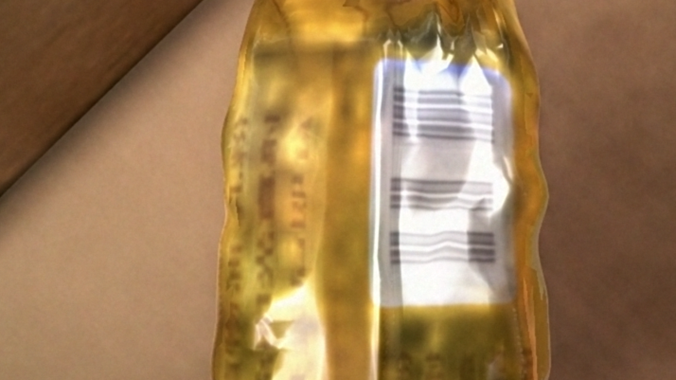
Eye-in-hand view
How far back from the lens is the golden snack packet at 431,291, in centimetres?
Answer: 12.4
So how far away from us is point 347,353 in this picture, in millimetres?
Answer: 123
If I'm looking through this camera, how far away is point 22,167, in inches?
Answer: 8.2
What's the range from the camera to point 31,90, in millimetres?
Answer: 184
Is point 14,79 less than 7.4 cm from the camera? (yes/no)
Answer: no
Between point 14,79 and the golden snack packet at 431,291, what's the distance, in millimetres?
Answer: 100
